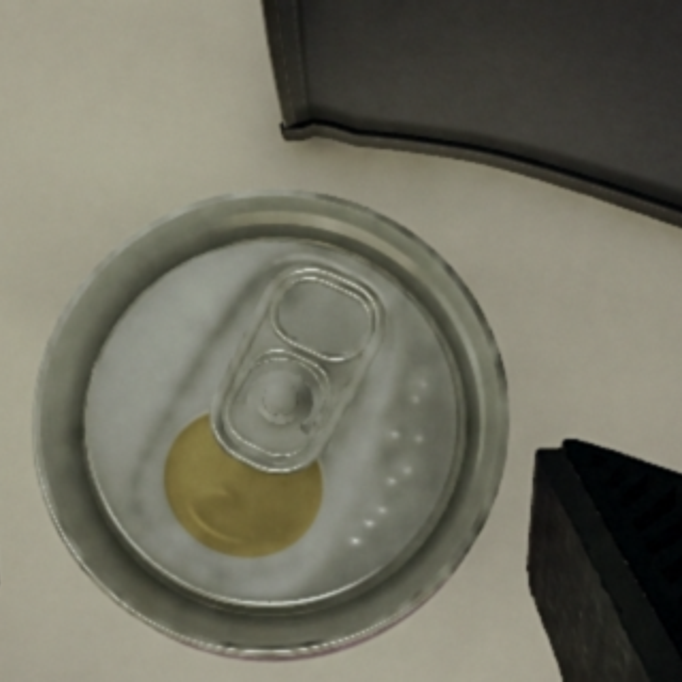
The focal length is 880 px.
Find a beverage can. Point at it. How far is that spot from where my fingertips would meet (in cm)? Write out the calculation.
Where the fingertips would meet: pixel (262, 513), depth: about 12.8 cm
Beverage can: pixel (273, 391), depth: about 10.4 cm
Ahead = object depth - fingertip depth = 10.4 - 12.8 = -2.4 cm
Right of the fingertips: about 0.3 cm
Down from the fingertips: about -1.9 cm
Straight-line distance = sqrt(ahead^2 + right^2 + down^2) = sqrt((-2.4)^2 + 0.3^2 + (-1.9)^2) = 3.1 cm
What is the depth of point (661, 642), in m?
0.086
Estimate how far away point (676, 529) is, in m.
0.104
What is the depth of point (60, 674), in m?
0.235
